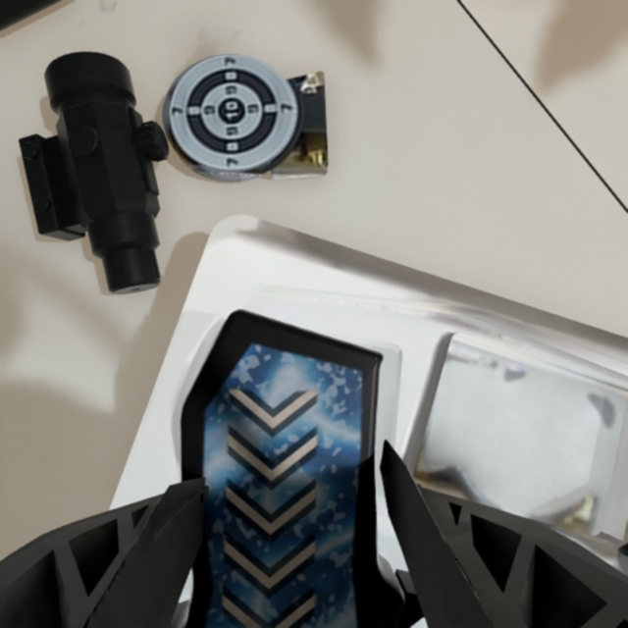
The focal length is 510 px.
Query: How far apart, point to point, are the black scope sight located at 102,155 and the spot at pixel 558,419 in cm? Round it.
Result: ~17 cm.
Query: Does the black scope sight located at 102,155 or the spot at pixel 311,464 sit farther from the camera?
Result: The black scope sight located at 102,155.
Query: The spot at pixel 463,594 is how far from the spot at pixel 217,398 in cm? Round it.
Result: ~6 cm.
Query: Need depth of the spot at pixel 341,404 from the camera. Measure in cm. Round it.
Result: ~11 cm.
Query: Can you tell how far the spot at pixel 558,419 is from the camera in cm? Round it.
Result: ~16 cm.
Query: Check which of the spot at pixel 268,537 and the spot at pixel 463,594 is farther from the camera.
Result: The spot at pixel 268,537.
